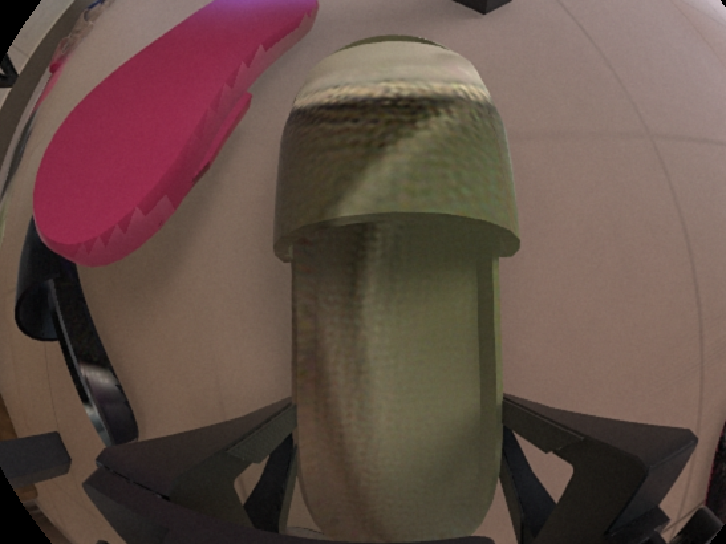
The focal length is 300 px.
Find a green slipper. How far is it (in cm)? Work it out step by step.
Location: (409, 323)
Edge pixels: (291, 288), (500, 288)
Span in pixels = 500 − 291 = 209 px
Real span ≈ 7.2 cm
Depth = focal length × real span ÷ span in pixels = 300 × 7.2 ÷ 209 = 10.3 cm
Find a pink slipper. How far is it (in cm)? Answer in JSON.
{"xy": [186, 98], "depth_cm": 10.5}
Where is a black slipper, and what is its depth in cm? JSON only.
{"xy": [48, 285], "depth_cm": 15.8}
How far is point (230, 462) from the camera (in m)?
0.05
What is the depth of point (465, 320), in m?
0.10
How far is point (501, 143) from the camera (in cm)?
8.9
